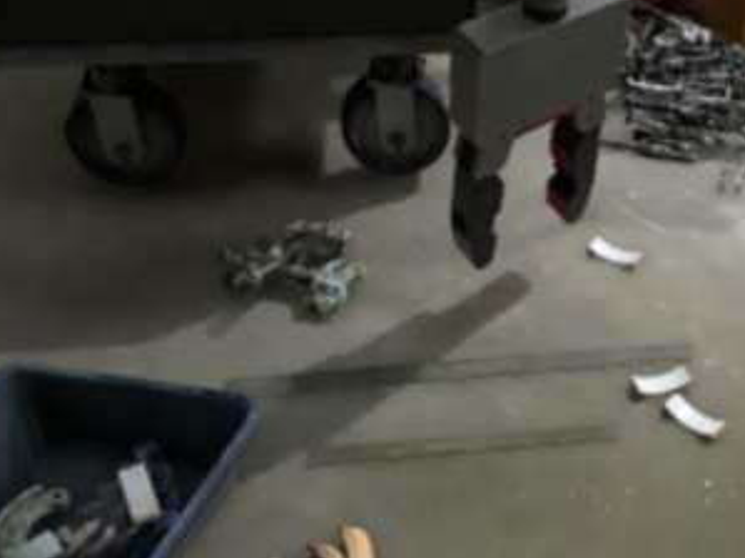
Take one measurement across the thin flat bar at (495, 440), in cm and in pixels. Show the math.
Actual size ≈ 30.7 cm
Edge pixels: (309, 457), (617, 429)
Size in the image = √((617 - 309)² + (457 - 429)²) = 309 px
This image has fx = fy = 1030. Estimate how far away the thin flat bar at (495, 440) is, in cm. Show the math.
Distance = focal length · actual size / size in the image = 1030 · 30.7 / 309 = 102.3 cm
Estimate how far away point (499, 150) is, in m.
1.001
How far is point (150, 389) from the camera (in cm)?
93.6
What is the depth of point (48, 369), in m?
0.947
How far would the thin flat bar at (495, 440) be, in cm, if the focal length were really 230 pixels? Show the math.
Distance = focal length · actual size / size in the image = 230 · 30.7 / 309 = 22.9 cm
